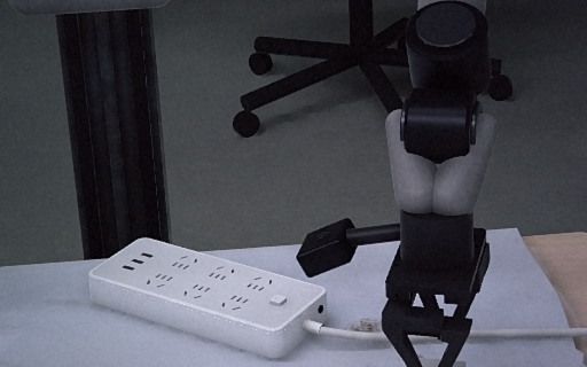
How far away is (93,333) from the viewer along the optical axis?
4.646ft

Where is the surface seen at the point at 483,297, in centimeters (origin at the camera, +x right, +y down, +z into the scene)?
(17.3, 10.4, 144.1)

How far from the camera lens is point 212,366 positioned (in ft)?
4.451

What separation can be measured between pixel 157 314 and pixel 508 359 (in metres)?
0.316

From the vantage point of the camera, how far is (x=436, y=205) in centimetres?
119.7

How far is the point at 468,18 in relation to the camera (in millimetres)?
1207

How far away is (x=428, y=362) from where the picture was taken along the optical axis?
1293mm

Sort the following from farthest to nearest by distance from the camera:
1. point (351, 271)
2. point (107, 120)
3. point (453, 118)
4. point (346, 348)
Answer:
point (107, 120) → point (351, 271) → point (346, 348) → point (453, 118)

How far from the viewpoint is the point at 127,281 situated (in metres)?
1.438

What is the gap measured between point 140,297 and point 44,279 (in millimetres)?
134

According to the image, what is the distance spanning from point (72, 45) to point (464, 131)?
0.663 m

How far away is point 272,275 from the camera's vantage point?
1.435 m

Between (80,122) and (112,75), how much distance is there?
6.6cm

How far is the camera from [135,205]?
72.08 inches

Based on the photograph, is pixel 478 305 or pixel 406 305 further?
pixel 478 305

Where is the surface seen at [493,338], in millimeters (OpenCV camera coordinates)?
(174, 135, 1376)

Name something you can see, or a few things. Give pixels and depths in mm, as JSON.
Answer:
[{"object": "white power strip", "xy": [278, 314], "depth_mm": 1371}, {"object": "white power cord", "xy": [518, 334], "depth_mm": 1370}]

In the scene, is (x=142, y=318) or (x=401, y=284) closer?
(x=401, y=284)
